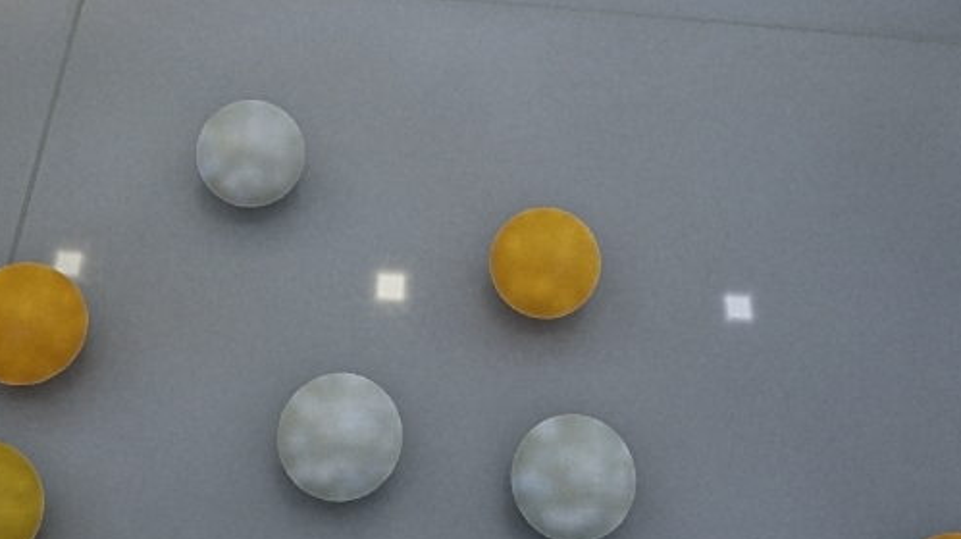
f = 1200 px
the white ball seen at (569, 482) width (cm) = 3.9
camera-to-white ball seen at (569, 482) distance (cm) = 37.3
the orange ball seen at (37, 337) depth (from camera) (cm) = 38.5
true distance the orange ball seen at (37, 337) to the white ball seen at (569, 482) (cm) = 17.5
